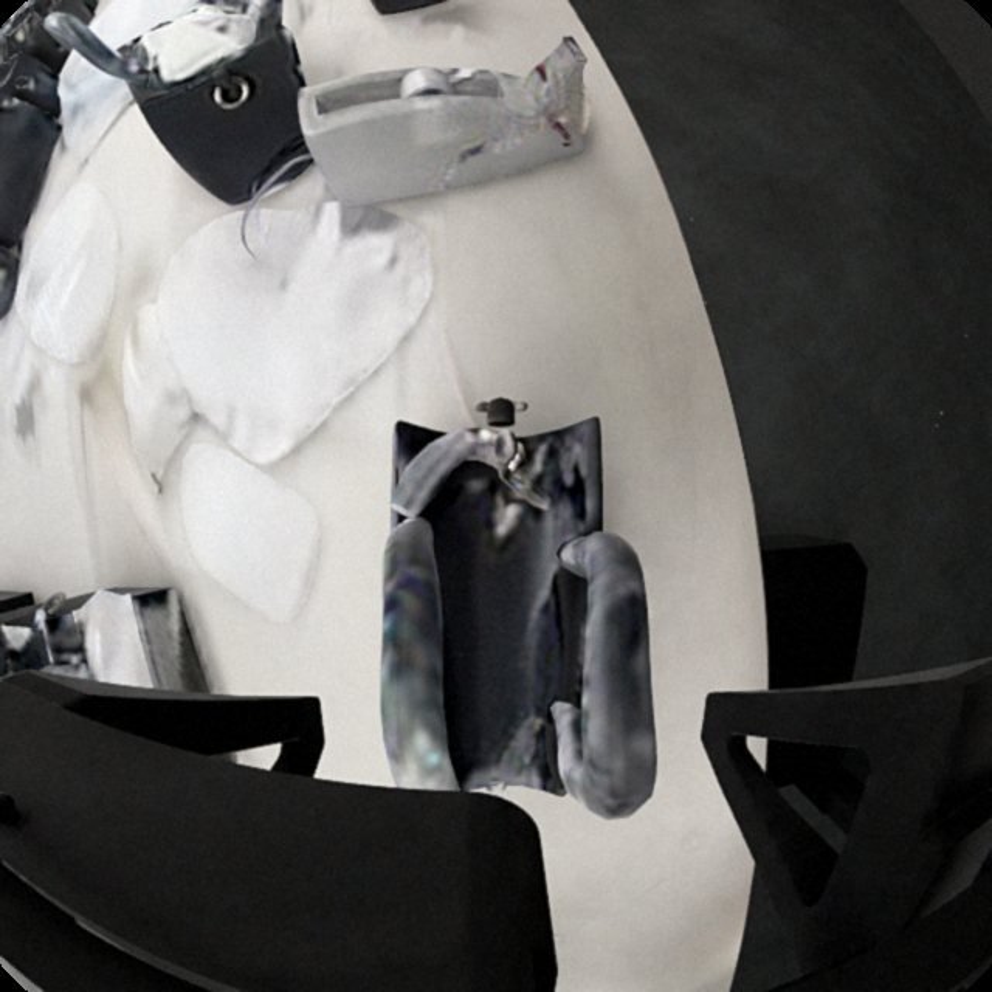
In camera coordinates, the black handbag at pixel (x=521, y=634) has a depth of 20.3 cm.
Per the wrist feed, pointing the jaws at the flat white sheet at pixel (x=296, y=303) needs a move up.
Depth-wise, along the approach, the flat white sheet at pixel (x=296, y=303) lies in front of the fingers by 20.1 cm.
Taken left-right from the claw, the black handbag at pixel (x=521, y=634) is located 0.6 cm to the right.
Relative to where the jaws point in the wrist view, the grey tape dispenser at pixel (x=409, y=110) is 31.5 cm up.
